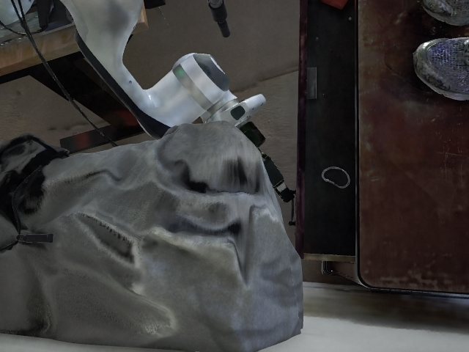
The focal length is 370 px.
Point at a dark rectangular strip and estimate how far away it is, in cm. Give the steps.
Location: (310, 95)
Opposite edges: (311, 67), (311, 99)
Apparent span = 99 - 67 = 32 px
True span ≈ 7.6 cm
Distance = focal length · true span / apparent span = 370 · 7.6 / 32 = 87.9 cm
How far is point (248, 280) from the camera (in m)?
0.404
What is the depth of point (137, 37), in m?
1.715
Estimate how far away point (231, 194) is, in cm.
40.4
